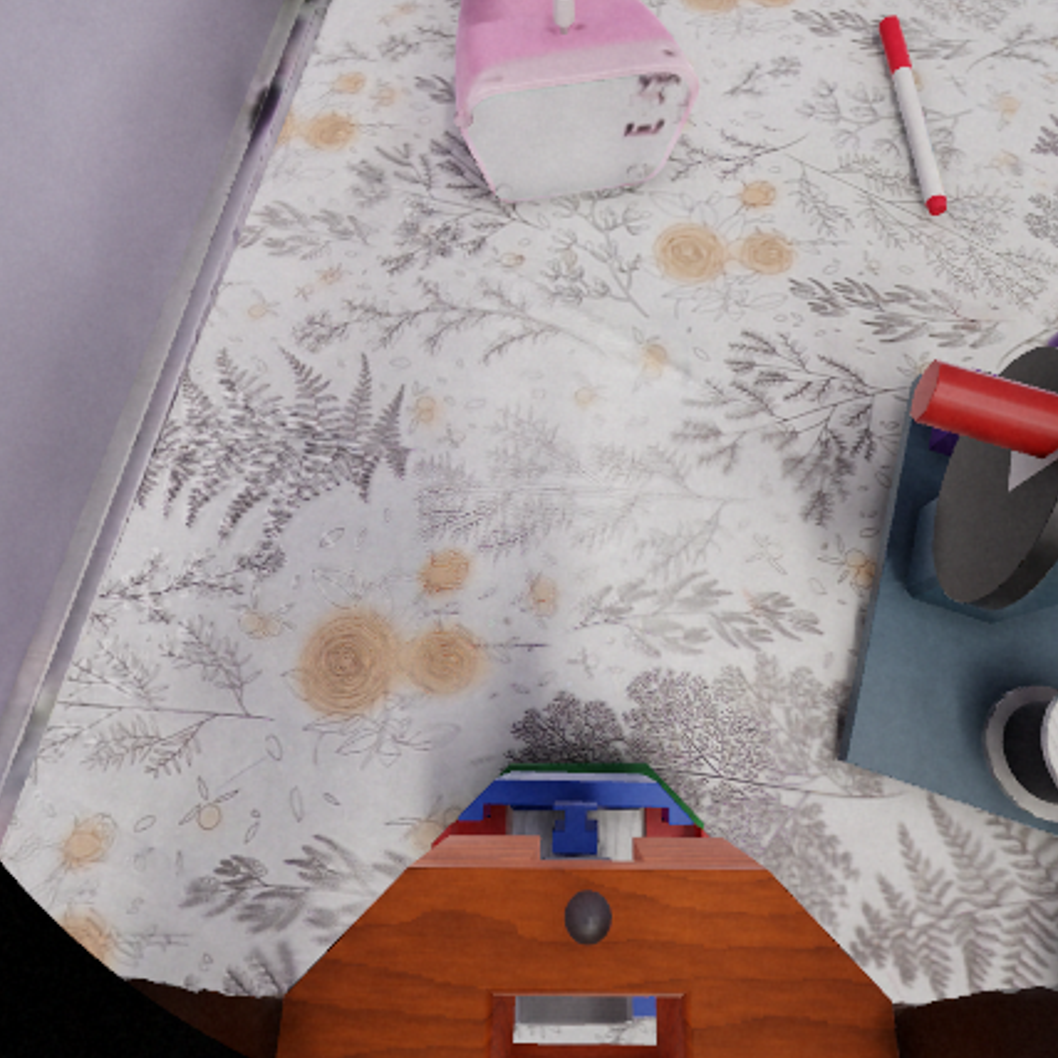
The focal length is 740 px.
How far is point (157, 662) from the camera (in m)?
0.32
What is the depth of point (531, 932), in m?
0.09
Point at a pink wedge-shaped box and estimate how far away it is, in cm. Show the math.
Pixel: (543, 18)
Opposite edges: (456, 62), (668, 32)
Span in pixels = sqrt((668 - 456)^2 + (62 - 32)^2) = 214 px
Actual span ≈ 10.3 cm
Depth = focal length * actual span / span in pixels = 740 * 10.3 / 214 = 35.6 cm
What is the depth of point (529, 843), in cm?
11.9
